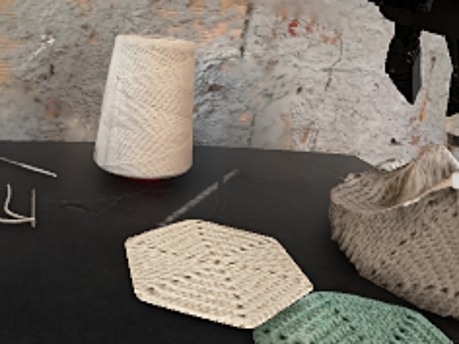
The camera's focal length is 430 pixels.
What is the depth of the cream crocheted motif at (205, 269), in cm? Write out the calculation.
Real size ≈ 15.7 cm
Endpoints: (126, 250), (305, 294)
Size in pixels = √((305 - 126)² + (294 - 250)²) = 184 px
Depth = focal length · real size / size in pixels = 430 · 15.7 / 184 = 36.7 cm
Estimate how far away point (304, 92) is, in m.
0.76
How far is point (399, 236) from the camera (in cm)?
39.8
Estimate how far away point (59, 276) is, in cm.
30.9
